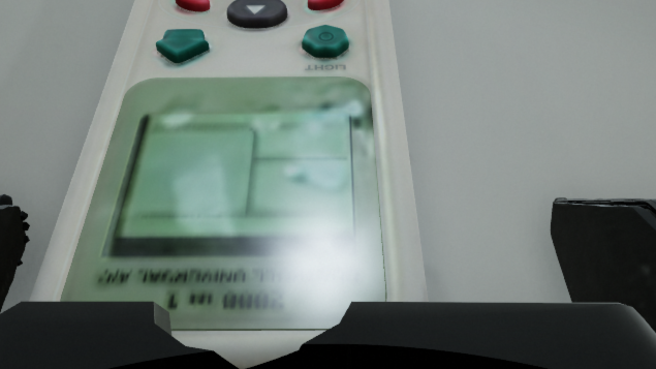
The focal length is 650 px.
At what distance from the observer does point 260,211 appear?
0.09m

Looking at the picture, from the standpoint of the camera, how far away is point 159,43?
4.34 inches

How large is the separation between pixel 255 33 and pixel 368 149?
0.114ft

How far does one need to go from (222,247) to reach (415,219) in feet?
0.09

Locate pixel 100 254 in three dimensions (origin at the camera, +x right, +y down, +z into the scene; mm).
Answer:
(-28, 9, 82)

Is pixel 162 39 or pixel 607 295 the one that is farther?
pixel 162 39

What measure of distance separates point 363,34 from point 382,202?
0.128 ft

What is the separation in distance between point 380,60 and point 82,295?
60 millimetres

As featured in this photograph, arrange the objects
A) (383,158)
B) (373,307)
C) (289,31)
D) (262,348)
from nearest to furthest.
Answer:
(373,307) → (262,348) → (383,158) → (289,31)

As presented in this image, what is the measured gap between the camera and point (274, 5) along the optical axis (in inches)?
4.62

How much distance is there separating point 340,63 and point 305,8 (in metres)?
0.02

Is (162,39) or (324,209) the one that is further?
(162,39)

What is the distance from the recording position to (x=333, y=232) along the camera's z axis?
0.277 ft

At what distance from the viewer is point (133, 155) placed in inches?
3.70

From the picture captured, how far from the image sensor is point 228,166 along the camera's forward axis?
9.2cm

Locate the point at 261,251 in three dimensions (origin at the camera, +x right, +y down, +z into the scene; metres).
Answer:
(-0.008, 0.008, 0.082)

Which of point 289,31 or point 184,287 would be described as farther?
point 289,31

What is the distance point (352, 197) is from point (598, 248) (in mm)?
32

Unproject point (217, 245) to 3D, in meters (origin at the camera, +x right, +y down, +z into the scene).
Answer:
(-0.014, 0.008, 0.083)

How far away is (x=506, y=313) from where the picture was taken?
0.02 m

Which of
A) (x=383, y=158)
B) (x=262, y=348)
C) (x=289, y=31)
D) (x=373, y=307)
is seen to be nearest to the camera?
(x=373, y=307)

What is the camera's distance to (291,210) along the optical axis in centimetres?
8.7

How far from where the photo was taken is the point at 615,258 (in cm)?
7.6
